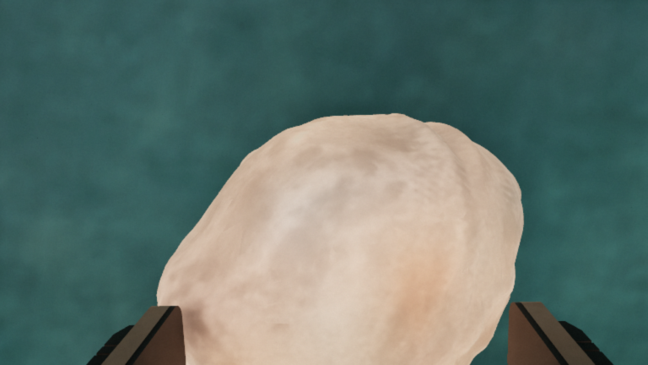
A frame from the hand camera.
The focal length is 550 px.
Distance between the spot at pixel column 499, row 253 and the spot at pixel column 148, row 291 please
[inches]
6.1
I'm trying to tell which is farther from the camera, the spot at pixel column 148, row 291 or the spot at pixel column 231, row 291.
spot at pixel column 148, row 291
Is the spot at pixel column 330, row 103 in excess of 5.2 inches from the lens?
yes
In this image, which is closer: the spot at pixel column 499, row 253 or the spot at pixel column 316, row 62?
spot at pixel column 499, row 253
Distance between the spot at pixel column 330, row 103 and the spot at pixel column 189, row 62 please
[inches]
2.3
